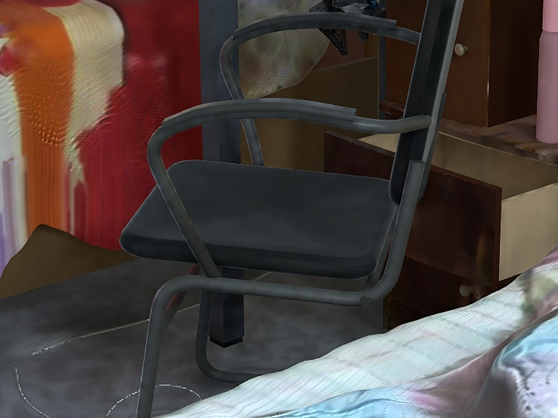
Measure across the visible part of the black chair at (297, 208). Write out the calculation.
Physical span ≈ 40.3 cm
Opposite edges: (148, 163), (407, 241)
Apparent span = √((407 - 148)² + (241 - 163)²) = 270 px
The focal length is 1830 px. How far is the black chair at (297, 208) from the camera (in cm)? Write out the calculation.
Depth = focal length × physical span / apparent span = 1830 × 40.3 / 270 = 273.1 cm
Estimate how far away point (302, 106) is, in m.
2.62
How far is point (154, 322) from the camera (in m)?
2.82
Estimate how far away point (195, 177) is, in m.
3.11
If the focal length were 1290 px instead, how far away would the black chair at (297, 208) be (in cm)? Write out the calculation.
Depth = focal length × physical span / apparent span = 1290 × 40.3 / 270 = 192.5 cm
